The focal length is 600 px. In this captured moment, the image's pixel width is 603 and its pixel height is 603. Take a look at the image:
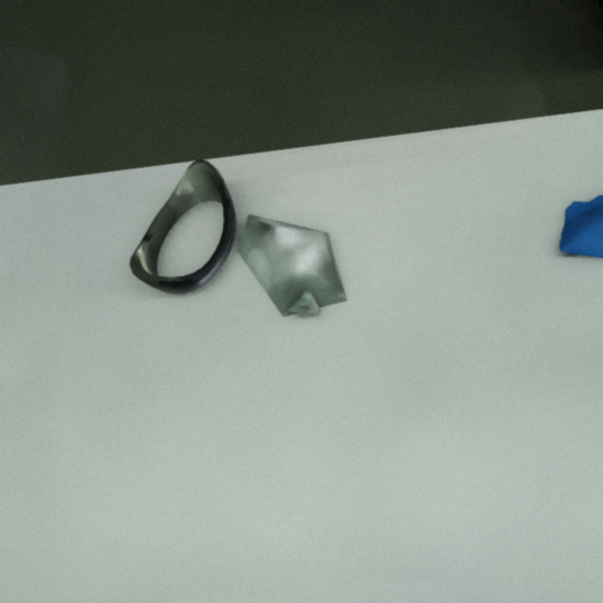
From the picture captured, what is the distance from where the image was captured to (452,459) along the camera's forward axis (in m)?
0.711

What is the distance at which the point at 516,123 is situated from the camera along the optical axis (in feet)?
2.737

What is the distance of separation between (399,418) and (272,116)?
4.190 ft

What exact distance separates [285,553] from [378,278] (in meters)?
0.359

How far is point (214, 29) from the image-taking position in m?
1.925

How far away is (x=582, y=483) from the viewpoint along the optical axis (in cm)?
68.1

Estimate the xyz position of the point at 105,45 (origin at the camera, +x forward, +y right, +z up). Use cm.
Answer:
(197.5, -64.3, 84.1)

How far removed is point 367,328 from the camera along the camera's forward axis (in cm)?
77.6

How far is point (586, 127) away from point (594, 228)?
6.62 inches

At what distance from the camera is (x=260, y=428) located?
0.758m

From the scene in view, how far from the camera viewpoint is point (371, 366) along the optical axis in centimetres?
76.0

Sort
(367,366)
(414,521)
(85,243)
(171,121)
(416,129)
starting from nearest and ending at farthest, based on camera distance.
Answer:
(414,521) < (367,366) < (85,243) < (416,129) < (171,121)

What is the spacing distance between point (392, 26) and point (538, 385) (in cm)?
144.2

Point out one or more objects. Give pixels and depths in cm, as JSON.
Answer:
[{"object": "dark grey curved ring", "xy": [205, 188], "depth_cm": 83.5}]

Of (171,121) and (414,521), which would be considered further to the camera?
(171,121)

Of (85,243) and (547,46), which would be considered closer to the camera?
(85,243)

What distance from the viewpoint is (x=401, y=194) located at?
82.8 cm

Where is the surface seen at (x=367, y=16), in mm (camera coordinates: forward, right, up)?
(1847, 204, 876)
